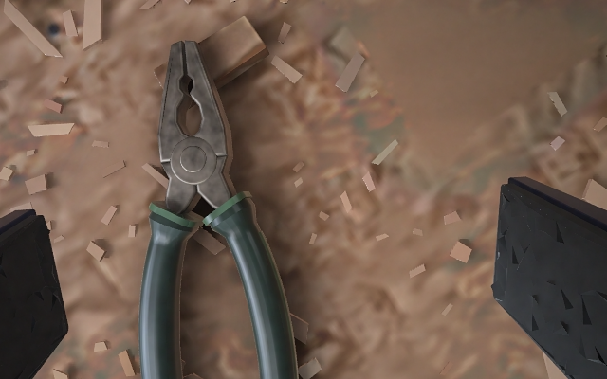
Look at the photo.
Per the wrist feed, pointing the jaws at the point at [271, 326] needs a move down.
To bring the fingertips to the wood offcut, the gripper must move 0.8 inches left, 1.4 inches up and 3.8 inches forward.
From the end effector fingertips to the green handled pliers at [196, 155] it is 3.3 inches.
Distance from the fingertips to the point at [179, 152]: 3.4 inches.
Measured along the approach axis, the fingertips are short of the point at [202, 170] by 3.0 inches.
Ignoring sideways offset, the point at [271, 326] is ahead of the fingertips along the tool axis by 2.2 inches.
